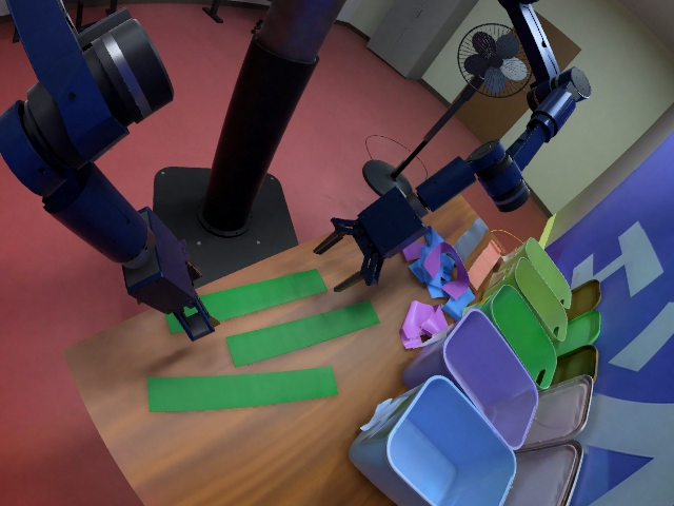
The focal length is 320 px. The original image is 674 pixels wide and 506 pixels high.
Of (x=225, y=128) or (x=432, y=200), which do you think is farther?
(x=225, y=128)

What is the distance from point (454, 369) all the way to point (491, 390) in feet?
0.314

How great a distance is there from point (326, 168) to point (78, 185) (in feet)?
6.467

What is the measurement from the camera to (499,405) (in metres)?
0.575

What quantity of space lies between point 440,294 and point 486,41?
1.507m

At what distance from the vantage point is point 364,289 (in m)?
0.652

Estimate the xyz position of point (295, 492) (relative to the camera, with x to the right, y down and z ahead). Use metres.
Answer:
(-0.060, 0.345, 0.375)

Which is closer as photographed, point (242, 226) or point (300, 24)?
point (300, 24)

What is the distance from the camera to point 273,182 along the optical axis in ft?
3.982

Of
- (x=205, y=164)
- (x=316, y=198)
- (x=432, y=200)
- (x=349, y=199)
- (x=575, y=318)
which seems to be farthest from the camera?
(x=349, y=199)

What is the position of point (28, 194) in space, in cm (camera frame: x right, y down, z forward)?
(-143.4, -27.2, 100.3)

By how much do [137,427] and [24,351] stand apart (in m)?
0.944

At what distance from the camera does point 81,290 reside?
3.179ft

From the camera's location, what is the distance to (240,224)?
3.236 feet

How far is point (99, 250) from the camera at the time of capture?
207 millimetres

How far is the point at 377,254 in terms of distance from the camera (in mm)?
504

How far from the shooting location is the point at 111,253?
0.214 m
